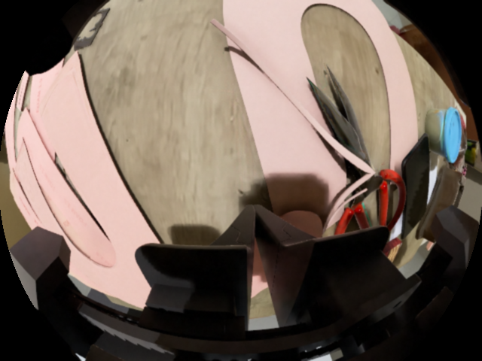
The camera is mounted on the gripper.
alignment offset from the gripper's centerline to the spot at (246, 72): left: 0.4 centimetres, then up: 9.1 centimetres
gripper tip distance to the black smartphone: 22.6 centimetres
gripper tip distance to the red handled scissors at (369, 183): 11.1 centimetres
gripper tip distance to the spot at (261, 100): 7.4 centimetres
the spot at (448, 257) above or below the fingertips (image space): below
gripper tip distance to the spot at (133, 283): 17.8 centimetres
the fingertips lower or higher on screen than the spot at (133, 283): higher
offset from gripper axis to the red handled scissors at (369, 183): right: 10.9 centimetres, then up: 1.3 centimetres
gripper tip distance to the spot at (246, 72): 9.2 centimetres
